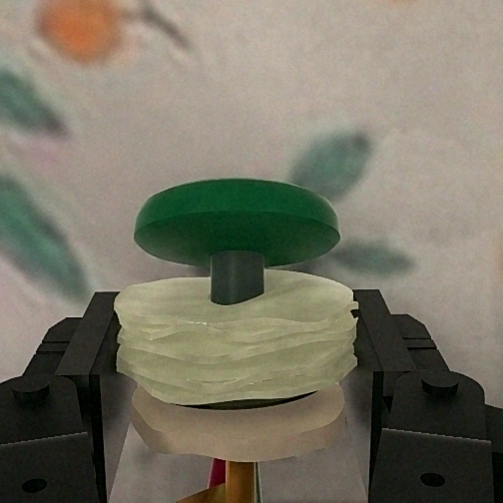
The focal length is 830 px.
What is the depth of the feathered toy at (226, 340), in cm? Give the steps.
Actual size ~ 3.8 cm
Endpoints: (117, 340), (355, 340)
Apparent size = 355 - 117 = 238 px
Distance = focal length * actual size / apparent size = 830 * 3.8 / 238 = 13.3 cm
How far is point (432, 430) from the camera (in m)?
0.10
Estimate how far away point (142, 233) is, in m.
0.14
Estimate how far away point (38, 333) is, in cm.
20.8
